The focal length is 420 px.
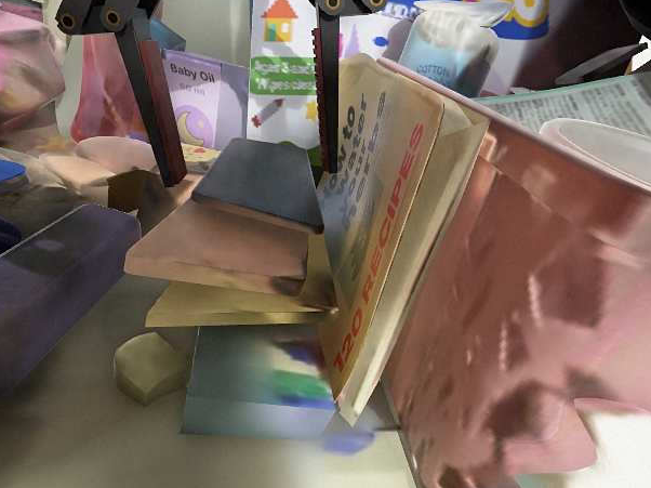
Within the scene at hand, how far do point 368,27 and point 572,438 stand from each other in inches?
10.80

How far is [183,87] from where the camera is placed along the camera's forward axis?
315mm

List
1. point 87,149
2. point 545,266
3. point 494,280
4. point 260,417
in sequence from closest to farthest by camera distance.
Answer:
point 545,266 → point 494,280 → point 260,417 → point 87,149

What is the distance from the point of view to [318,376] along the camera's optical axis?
17.1cm

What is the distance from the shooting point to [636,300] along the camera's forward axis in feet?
0.314

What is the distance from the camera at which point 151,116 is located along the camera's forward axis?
0.208 meters

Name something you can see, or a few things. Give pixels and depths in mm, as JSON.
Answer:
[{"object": "dark blue-grey slab", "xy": [260, 171], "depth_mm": 246}]

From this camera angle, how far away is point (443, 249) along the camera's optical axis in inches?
6.38

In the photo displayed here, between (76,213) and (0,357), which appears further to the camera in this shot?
(76,213)

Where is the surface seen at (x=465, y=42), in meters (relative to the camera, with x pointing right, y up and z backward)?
(0.080, 0.115, -0.241)

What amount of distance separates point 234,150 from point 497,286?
196 mm

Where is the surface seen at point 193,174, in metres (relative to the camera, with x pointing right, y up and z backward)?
(-0.082, 0.043, -0.260)

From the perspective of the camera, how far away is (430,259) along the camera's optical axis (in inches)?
5.81

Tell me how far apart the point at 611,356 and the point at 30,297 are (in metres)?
0.191

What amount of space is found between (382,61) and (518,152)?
0.569 ft

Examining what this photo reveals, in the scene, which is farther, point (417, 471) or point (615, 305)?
point (417, 471)

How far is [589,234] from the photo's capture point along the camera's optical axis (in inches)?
3.70

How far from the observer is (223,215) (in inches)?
7.87
